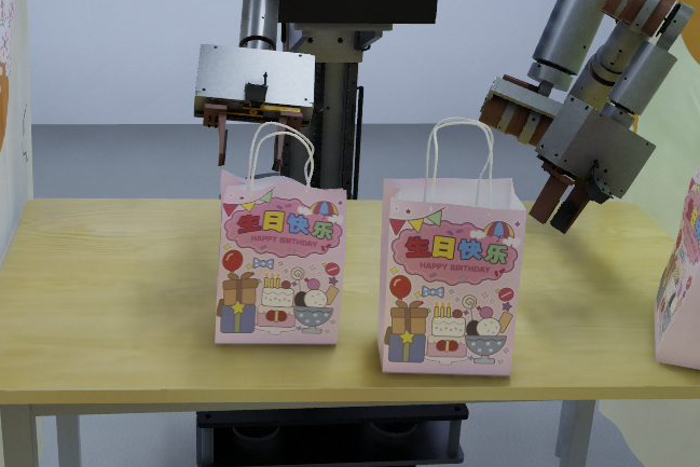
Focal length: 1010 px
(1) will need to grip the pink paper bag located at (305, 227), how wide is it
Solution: 14.8 cm
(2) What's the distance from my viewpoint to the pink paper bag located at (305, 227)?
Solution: 117.4 cm
